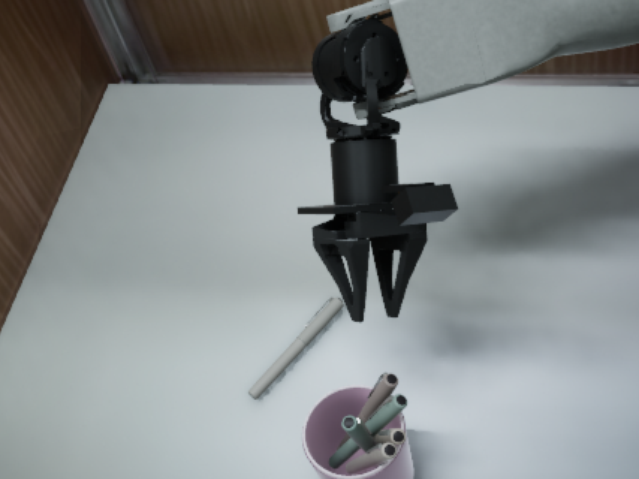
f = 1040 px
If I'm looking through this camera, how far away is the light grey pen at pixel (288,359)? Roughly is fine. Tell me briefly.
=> Its depth is about 107 cm.
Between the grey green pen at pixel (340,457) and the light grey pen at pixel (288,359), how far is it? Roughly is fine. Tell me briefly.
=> 13 cm
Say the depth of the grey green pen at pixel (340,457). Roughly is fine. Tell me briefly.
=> I'd estimate 97 cm.
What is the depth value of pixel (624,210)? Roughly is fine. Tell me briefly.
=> Somewhere near 111 cm.
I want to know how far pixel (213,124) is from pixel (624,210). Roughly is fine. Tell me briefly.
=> ~51 cm
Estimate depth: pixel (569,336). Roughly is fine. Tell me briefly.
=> Estimated at 104 cm.
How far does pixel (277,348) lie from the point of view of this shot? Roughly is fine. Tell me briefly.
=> That's 109 cm.
